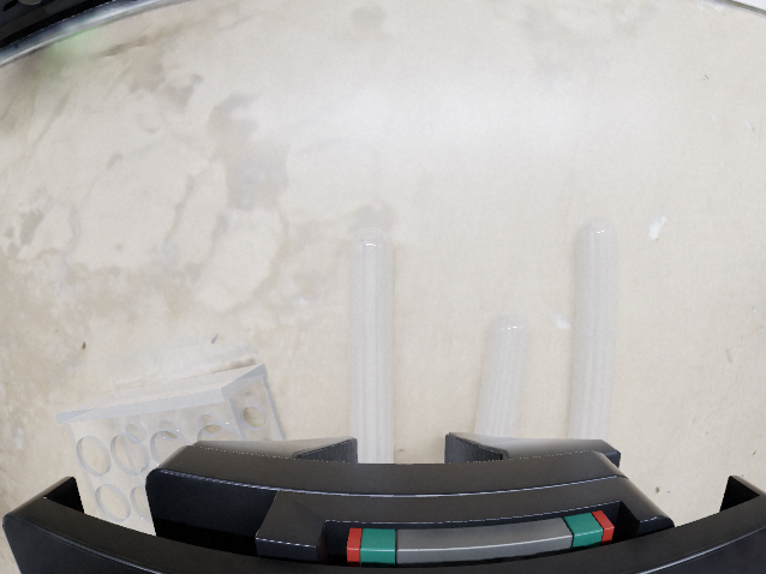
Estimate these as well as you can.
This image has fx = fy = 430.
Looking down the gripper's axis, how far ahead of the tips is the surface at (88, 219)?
2.2 centimeters
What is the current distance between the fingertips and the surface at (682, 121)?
16.4 centimeters
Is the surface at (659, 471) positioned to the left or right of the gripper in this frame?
Right
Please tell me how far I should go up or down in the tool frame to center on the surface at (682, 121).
11.7 centimeters up
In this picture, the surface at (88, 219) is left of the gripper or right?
Left
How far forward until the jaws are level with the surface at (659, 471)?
0.8 centimeters
